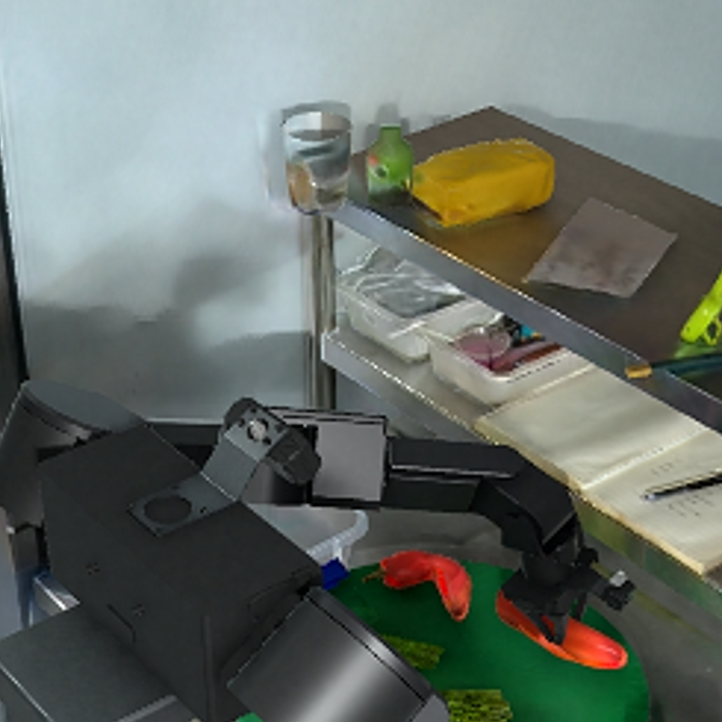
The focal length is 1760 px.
Query: What is the true length of the yellow packet at (464, 172), not its size in pixels?
Result: 18 cm
Query: Estimate the distance that separates the flat grey sheet at (596, 260) and the red pepper at (608, 655).
Result: 45 cm
Query: Which of these two is further from the camera: the red pepper at (608, 655), the translucent tub at (411, 346)?
Result: the translucent tub
